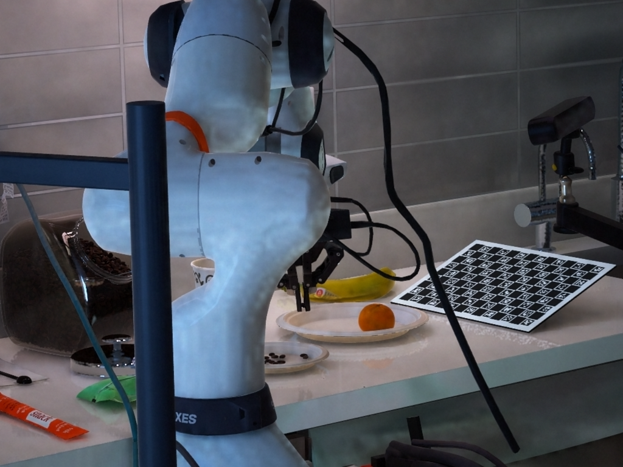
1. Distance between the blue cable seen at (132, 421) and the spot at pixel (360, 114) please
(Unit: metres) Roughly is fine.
About 1.1 m
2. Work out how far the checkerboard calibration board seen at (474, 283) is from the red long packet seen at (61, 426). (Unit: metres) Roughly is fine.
About 0.9 m
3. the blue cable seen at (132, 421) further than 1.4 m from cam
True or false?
True
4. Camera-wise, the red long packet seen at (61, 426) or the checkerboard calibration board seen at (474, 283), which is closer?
The red long packet
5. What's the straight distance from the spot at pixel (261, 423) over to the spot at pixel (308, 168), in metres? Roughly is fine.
About 0.3 m
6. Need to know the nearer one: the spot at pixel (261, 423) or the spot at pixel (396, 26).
The spot at pixel (261, 423)
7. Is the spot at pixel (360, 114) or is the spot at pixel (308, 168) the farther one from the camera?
The spot at pixel (360, 114)
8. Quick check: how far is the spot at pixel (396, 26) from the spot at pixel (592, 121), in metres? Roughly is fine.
About 0.5 m
